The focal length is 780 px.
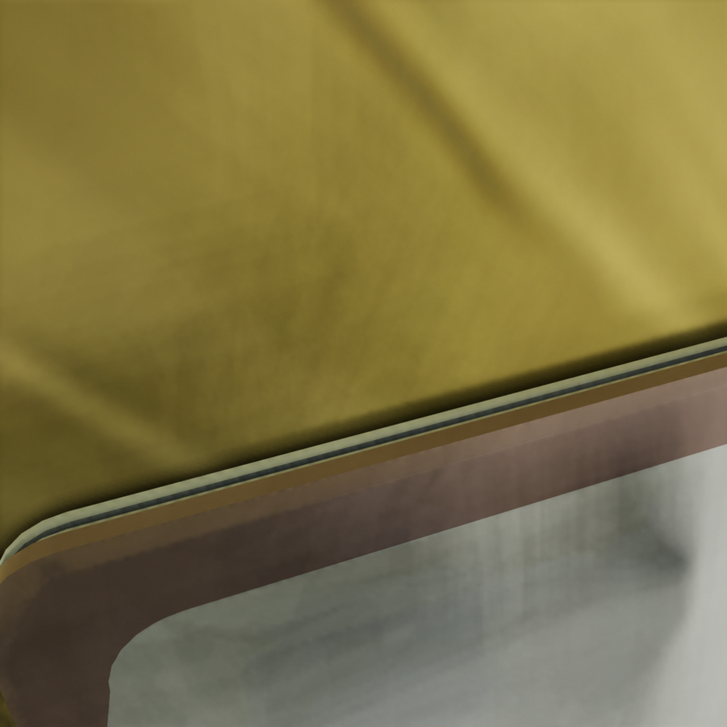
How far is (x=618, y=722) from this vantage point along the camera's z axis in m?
0.121

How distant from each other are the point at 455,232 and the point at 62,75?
1.76 inches

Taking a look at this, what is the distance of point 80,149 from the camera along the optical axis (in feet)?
0.246

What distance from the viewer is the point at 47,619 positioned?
0.266ft

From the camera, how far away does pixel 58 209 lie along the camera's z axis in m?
0.077

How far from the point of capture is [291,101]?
79 millimetres

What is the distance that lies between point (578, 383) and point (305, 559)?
0.042 metres

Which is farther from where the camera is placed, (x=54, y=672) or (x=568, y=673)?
(x=568, y=673)

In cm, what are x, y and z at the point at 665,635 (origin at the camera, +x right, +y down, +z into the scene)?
(4.5, 4.0, 11.6)

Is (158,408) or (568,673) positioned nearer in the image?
(158,408)

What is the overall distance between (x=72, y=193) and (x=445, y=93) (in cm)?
4.0

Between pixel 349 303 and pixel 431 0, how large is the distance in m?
0.033

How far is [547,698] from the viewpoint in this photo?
113 mm

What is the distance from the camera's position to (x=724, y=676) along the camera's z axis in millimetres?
126

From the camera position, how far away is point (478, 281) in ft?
0.315

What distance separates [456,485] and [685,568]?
4.3 cm

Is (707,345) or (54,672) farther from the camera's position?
(707,345)

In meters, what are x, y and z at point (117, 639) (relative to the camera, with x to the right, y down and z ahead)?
(-0.027, 0.030, 0.085)

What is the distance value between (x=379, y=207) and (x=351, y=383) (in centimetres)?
2.2

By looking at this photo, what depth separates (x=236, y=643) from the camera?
0.090 metres

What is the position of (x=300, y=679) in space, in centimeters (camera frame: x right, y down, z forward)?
(-0.8, 3.9, 9.6)
